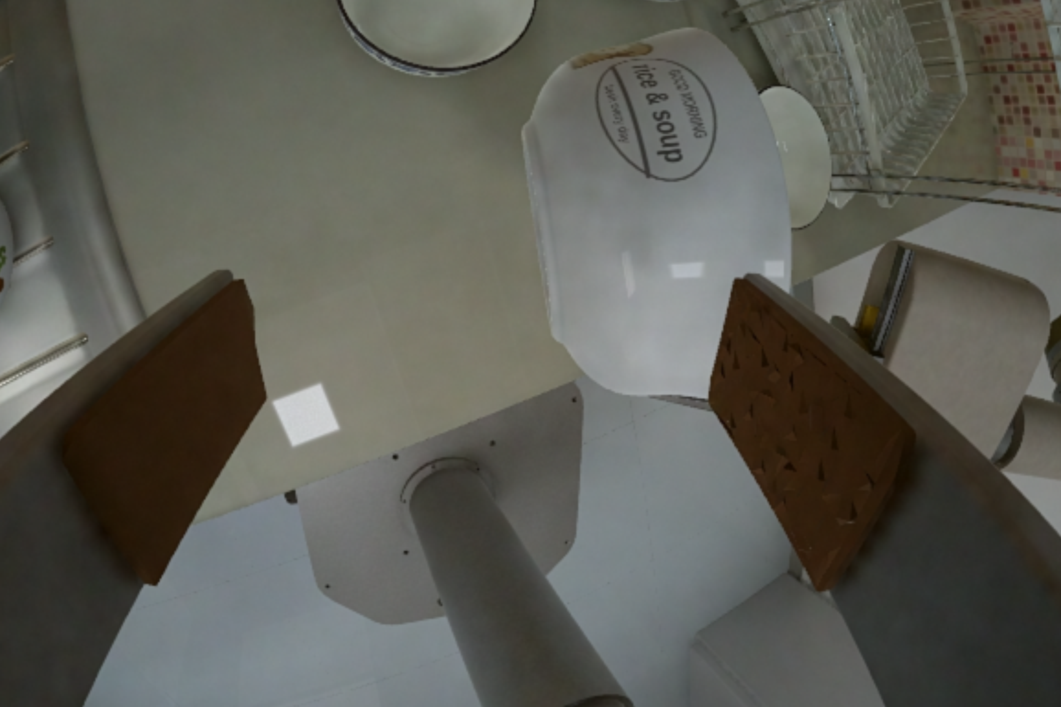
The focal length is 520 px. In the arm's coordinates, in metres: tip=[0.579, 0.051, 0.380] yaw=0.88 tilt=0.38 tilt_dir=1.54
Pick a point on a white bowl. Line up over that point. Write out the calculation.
White bowl: at (628, 219)
Going straight down, the gripper lands at: (359, 251)
Gap right in the picture: about 0.047 m
Gap up in the picture: about 0.022 m
Picture right, in the arm's axes = (cos(yaw), sin(yaw)) = (cos(0.88), sin(0.88)) = (0.637, 0.771)
Picture up, in the arm's axes = (-sin(yaw), cos(yaw)) = (-0.771, 0.637)
Move = gap right * picture right + gap up * picture up = 0.047 * (0.637, 0.771) + 0.022 * (-0.771, 0.637) = (0.013, 0.050) m
Target = tip + move = (0.579, 0.051) + (0.013, 0.050) = (0.592, 0.101) m
Distance to move = sqrt(0.013^2 + 0.050^2) = 0.052 m
Lined up to begin with (within 0.02 m)? 0.052 >= 0.02, so no
